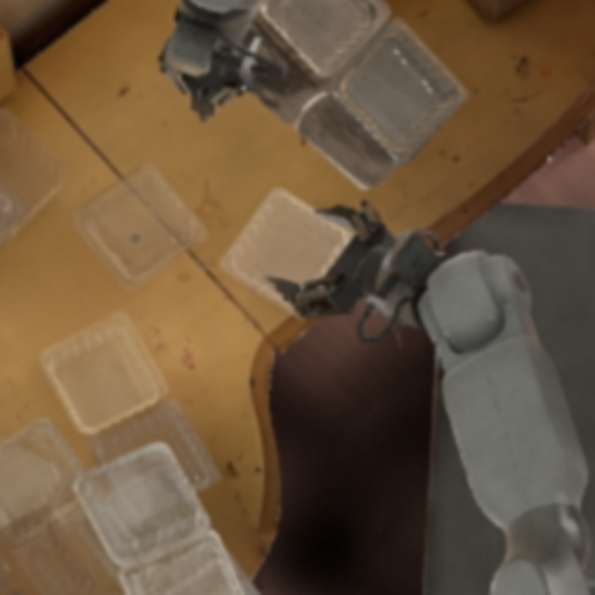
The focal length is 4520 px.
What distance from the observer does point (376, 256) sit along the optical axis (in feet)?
14.258

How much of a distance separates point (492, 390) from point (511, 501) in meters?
0.113

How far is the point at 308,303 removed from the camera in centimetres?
438.7

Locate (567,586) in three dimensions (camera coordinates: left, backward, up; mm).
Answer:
(-240, -4008, -256)

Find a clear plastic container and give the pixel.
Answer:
(93, 374)

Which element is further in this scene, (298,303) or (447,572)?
(447,572)

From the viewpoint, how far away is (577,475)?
13.480 feet

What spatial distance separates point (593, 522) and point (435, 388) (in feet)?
0.767

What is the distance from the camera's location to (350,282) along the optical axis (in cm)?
436.2

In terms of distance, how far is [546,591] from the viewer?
3997mm

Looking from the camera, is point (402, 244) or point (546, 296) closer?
point (402, 244)

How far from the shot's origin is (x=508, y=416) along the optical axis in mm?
4130

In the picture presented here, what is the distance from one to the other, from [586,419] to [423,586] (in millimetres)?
256

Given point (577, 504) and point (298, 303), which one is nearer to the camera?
point (577, 504)

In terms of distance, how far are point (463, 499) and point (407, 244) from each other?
741 mm

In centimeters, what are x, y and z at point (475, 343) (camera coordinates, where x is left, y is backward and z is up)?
(-16.6, -421.5, -4.3)

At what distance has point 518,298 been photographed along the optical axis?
4208 millimetres

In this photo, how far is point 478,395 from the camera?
4155 millimetres
